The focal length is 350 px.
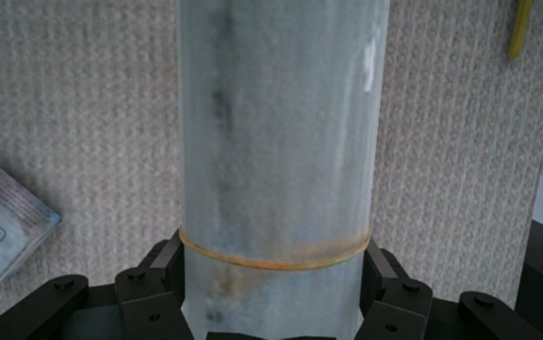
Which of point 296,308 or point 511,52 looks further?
point 511,52

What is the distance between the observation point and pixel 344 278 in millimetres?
122

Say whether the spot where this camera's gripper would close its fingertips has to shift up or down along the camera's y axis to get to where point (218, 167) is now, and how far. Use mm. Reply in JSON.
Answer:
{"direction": "up", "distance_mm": 36}

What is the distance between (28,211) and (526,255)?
486 millimetres

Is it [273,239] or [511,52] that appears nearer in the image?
[273,239]

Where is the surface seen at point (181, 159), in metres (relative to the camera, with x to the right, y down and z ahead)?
(-0.032, -0.004, 0.126)

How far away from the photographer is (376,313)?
8.4 cm

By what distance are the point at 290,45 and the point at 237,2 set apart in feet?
0.062

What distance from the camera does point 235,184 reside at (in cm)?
11.0

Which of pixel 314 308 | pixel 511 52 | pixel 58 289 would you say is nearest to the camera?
pixel 58 289

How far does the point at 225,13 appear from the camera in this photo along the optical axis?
0.329 ft

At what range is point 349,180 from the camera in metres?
0.114

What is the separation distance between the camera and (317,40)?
0.100 m

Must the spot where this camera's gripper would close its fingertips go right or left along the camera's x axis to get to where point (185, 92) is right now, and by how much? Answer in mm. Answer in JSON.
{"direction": "left", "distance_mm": 29}

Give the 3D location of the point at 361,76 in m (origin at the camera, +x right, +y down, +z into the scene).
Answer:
(0.028, -0.028, 0.108)

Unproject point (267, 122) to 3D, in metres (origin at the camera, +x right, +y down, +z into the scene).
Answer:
(-0.001, -0.014, 0.104)

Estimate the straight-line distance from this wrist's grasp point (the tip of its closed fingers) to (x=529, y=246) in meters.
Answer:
0.435

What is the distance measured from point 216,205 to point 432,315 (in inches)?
2.80

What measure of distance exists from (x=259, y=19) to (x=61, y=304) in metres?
0.092

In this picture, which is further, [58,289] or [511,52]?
[511,52]

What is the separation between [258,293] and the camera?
11.6cm

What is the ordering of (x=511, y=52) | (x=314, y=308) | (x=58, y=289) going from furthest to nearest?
(x=511, y=52), (x=314, y=308), (x=58, y=289)

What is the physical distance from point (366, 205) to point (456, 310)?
41mm

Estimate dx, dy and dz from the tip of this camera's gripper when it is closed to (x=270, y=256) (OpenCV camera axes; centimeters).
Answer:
(-0.1, -0.8, -3.8)

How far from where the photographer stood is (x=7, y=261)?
0.196m

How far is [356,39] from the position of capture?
0.342ft

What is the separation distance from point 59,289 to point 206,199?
1.86 inches
